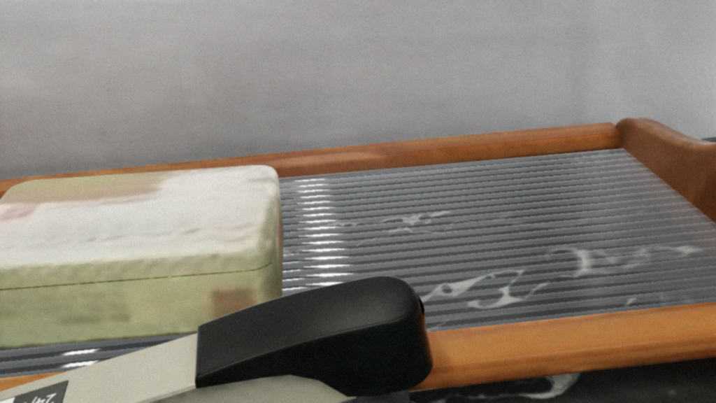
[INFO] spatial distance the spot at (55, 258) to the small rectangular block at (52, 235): 1.9 cm
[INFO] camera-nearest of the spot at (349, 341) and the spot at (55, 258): the spot at (349, 341)
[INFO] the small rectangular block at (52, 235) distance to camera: 25.7 cm
